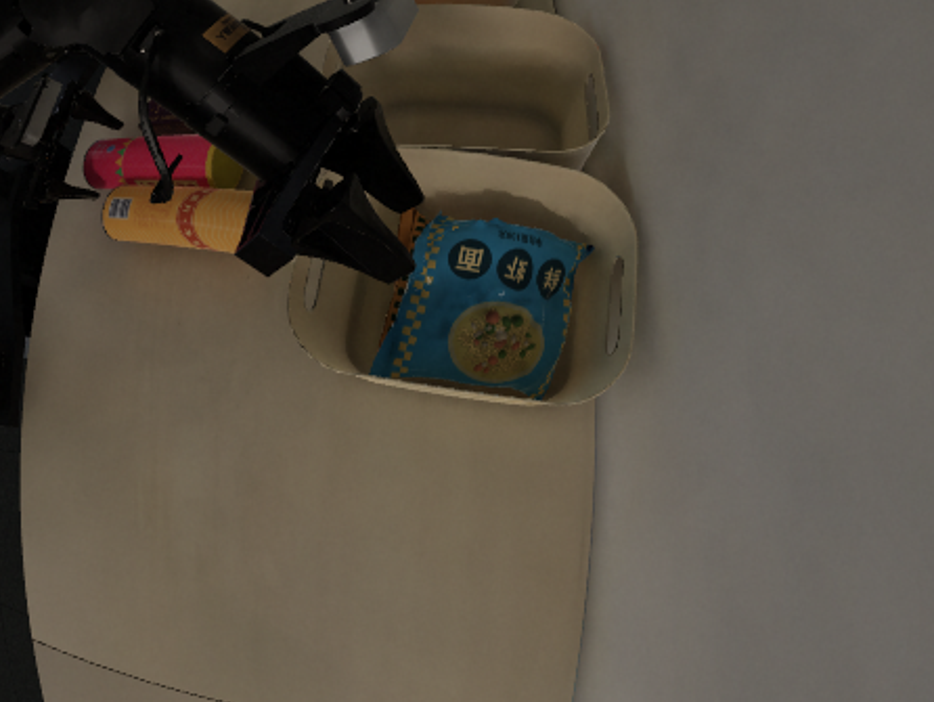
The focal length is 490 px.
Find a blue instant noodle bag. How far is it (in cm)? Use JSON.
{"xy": [465, 279], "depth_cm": 35.7}
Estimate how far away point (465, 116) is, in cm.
47.6
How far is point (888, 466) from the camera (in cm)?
9.7
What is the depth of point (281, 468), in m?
0.467
